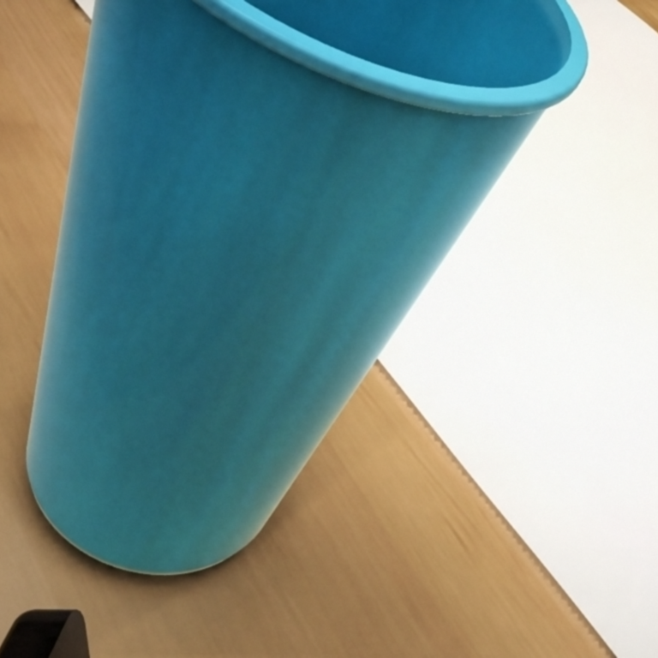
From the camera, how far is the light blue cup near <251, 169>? 14.3 cm
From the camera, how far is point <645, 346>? 35.9 cm
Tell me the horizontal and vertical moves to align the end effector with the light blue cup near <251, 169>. left: 2.7 cm, up: 5.0 cm
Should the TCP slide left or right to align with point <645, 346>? right
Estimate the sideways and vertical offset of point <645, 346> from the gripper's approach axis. right: 7.0 cm, down: 5.9 cm
